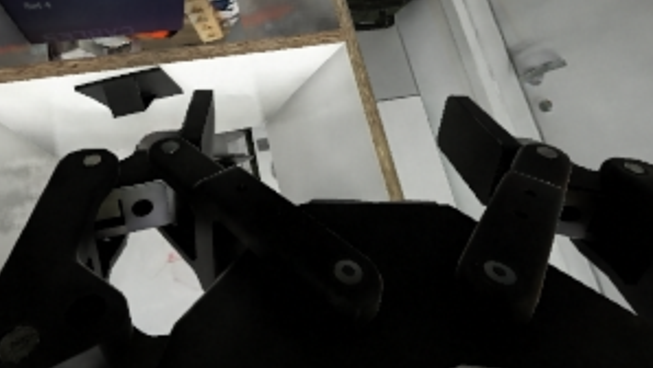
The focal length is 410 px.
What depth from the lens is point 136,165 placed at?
10.2 cm

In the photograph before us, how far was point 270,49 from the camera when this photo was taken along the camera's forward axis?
308 millimetres

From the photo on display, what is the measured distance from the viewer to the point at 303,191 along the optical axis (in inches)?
20.05

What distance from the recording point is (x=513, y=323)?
0.076 metres

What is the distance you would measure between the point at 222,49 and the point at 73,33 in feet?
0.828

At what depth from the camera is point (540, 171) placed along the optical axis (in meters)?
0.114

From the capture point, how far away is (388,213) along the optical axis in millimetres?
97

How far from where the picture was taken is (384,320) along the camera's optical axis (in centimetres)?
7.5

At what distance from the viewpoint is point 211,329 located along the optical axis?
0.226 ft

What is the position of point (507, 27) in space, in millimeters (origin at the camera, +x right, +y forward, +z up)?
(596, 1463, 565)

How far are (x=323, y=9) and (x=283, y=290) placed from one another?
330 mm

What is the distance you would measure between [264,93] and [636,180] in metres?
0.360

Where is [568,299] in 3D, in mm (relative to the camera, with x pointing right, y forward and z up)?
(40, 85, -17)

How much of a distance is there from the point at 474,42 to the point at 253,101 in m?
1.227

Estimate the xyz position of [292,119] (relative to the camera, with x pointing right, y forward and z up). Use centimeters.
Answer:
(-4.8, 48.8, 8.4)

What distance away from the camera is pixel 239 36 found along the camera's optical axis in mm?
1457
